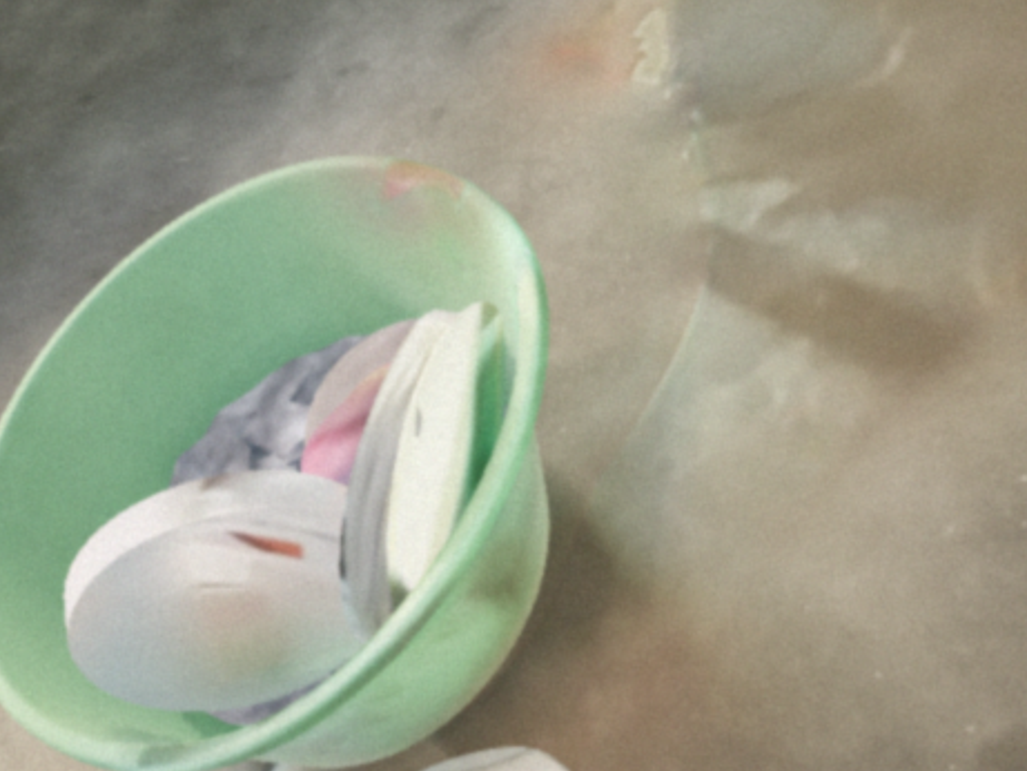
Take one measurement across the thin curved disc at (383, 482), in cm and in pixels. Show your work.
Physical span ≈ 17.8 cm
Opposite edges: (351, 630), (421, 316)
Span in pixels = sqrt((421 - 351)^2 + (630 - 316)^2) = 322 px
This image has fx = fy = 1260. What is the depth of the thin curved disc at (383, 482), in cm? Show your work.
Depth = focal length * physical span / span in pixels = 1260 * 17.8 / 322 = 69.7 cm
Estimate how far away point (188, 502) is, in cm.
70.4
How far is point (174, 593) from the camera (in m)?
0.738
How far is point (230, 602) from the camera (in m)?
0.757
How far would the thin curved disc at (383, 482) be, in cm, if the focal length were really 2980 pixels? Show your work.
Depth = focal length * physical span / span in pixels = 2980 * 17.8 / 322 = 164.7 cm
